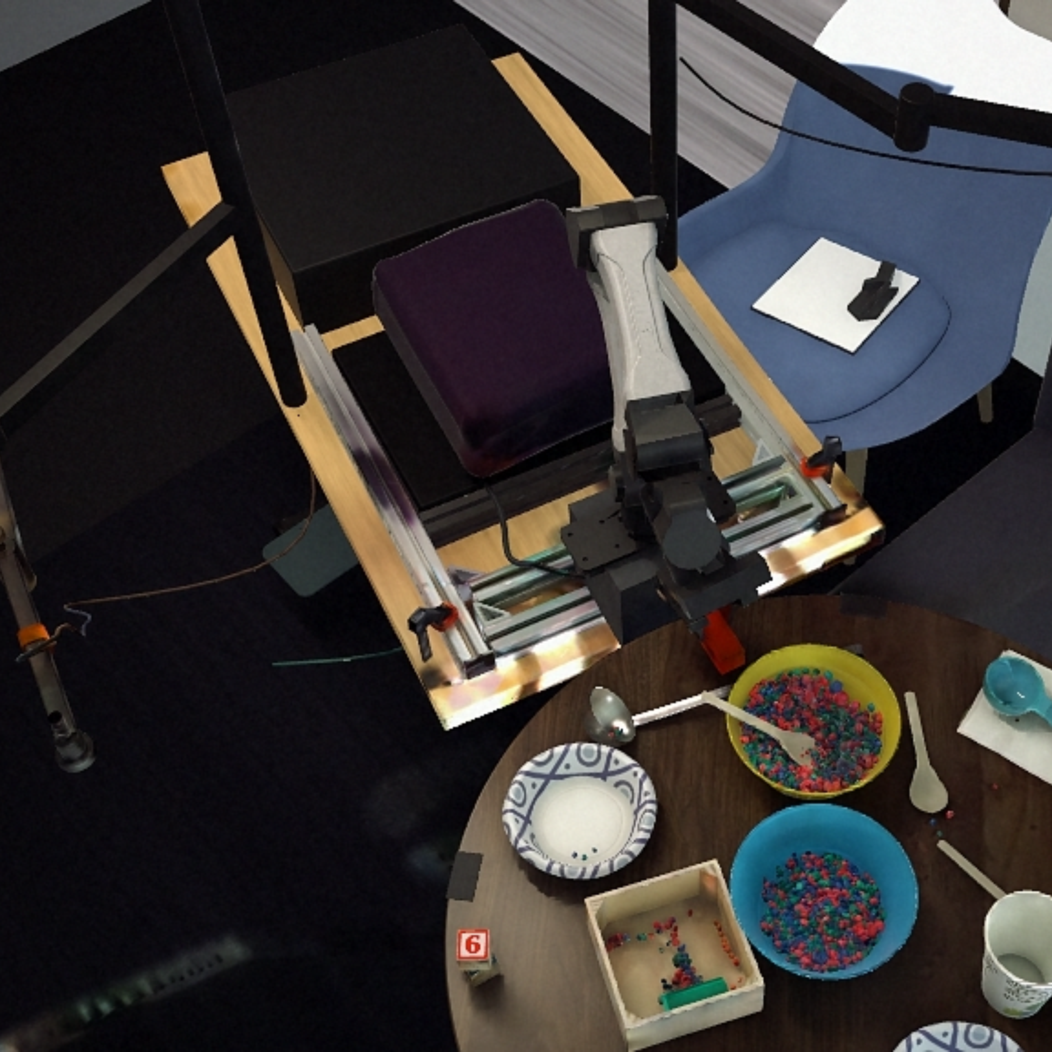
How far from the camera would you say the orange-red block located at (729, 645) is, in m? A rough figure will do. I'd say 1.7 meters.
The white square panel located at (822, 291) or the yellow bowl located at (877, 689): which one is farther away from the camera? The white square panel is the farther one.
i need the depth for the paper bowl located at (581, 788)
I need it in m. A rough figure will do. Looks like 1.6 meters.
